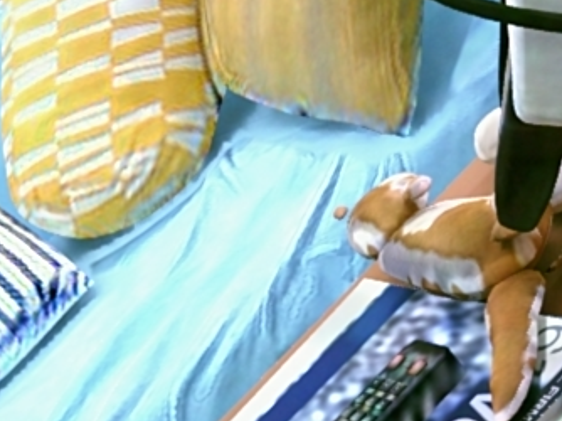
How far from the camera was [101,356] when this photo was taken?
134.3 centimetres

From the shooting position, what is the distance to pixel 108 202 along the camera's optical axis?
1.630 m

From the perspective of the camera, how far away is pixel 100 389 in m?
1.291

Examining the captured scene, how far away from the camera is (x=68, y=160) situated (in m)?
1.672

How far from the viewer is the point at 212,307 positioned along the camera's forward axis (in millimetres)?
1262

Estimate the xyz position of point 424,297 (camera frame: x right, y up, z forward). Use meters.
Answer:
(0.083, -0.050, 0.887)

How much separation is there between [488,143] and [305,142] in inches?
20.49

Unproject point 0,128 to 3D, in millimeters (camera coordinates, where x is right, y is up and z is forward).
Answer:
(-343, 100, 1884)

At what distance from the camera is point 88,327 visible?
145.7 cm

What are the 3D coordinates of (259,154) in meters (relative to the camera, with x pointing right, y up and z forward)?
(-0.021, 0.056, 1.535)

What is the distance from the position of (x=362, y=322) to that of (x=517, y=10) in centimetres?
48.6

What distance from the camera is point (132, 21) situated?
1.706m

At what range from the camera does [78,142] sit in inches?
65.83

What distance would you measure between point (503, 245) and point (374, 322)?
135mm

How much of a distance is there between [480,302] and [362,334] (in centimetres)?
8.8

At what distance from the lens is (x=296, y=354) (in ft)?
3.105

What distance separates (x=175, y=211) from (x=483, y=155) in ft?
2.199
